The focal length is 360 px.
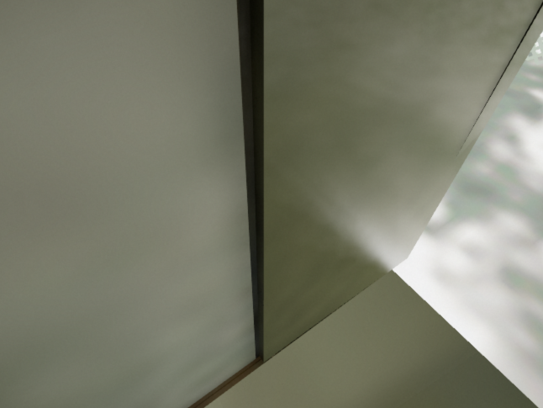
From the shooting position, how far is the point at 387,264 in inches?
89.09

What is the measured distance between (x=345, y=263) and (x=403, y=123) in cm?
80.2

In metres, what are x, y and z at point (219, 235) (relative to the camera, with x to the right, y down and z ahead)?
(-0.143, 0.086, 0.998)

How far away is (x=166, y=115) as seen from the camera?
64.1cm

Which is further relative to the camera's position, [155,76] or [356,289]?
[356,289]

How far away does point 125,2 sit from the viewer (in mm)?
484

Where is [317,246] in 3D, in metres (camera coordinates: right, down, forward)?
(0.171, 0.161, 1.379)

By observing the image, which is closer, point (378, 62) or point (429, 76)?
point (378, 62)

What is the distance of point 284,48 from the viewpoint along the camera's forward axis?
2.147 ft

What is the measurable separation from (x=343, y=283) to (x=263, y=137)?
4.453 ft

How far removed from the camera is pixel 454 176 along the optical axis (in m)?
1.87

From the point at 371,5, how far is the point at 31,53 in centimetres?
60.3

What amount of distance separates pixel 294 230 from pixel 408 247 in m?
1.41

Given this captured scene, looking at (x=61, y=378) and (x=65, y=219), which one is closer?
(x=65, y=219)

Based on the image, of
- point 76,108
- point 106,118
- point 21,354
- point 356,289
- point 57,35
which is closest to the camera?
point 57,35

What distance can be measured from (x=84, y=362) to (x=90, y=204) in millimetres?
588

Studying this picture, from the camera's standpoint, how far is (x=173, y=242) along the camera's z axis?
893mm

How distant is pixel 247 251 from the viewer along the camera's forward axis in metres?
1.16

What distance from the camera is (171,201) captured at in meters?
0.79

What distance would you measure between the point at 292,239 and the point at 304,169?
1.040ft

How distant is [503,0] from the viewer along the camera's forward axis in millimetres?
1020

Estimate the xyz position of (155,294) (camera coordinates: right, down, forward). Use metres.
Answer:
(-0.322, 0.249, 0.993)

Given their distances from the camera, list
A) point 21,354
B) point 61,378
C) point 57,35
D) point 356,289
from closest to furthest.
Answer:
point 57,35, point 21,354, point 61,378, point 356,289
